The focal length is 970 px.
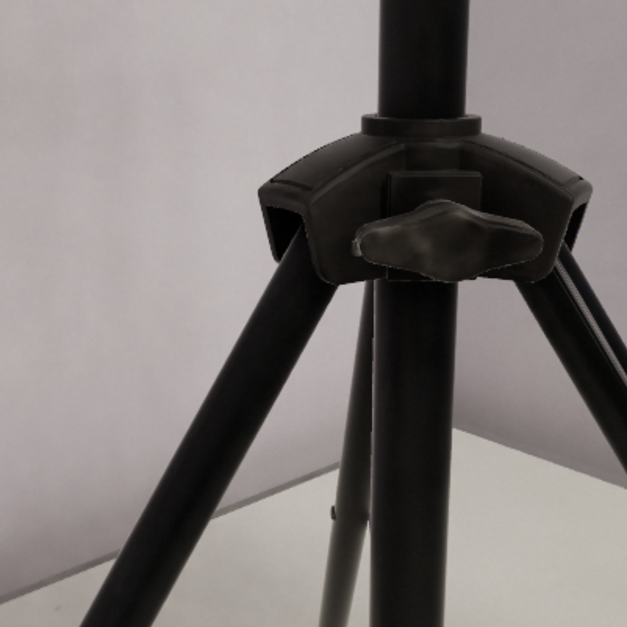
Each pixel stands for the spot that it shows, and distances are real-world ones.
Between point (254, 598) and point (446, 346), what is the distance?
367mm

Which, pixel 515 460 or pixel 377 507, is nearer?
pixel 377 507

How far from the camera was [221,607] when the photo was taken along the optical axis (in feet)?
1.750

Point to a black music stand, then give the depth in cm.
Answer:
(408, 189), 19.2 cm

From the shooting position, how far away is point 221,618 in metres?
0.523

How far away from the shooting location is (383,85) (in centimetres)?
20.2

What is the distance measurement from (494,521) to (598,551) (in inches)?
2.66

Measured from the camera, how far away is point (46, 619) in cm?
52.2

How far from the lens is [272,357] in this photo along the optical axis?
0.638 feet

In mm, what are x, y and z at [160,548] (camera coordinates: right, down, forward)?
(-30, 46, 192)

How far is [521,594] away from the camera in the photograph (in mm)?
546

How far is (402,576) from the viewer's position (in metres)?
0.227

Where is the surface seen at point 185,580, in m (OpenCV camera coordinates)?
(-0.074, 0.154, 0.560)

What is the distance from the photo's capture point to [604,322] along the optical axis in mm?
198

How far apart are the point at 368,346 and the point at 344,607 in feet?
0.554

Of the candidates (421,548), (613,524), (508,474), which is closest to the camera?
(421,548)

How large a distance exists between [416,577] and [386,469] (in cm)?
2.7

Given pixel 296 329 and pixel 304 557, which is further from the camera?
pixel 304 557
